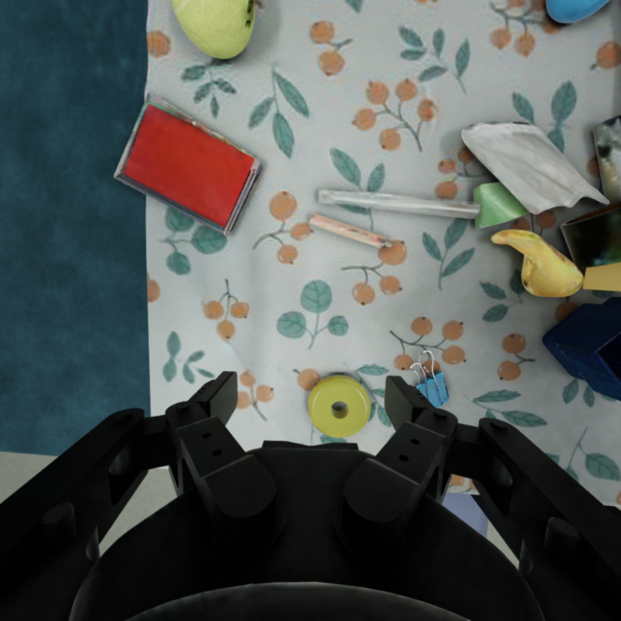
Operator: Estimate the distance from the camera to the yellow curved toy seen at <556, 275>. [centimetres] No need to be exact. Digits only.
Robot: 23
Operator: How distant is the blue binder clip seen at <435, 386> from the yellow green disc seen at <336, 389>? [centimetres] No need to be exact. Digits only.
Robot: 10
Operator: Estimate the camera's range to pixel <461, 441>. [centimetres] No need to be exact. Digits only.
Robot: 9
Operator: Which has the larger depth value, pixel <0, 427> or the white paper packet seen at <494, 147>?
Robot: pixel <0, 427>
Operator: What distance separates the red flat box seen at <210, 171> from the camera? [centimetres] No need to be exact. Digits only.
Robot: 24
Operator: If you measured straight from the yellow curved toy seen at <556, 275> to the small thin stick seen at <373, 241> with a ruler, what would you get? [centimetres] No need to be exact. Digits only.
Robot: 17
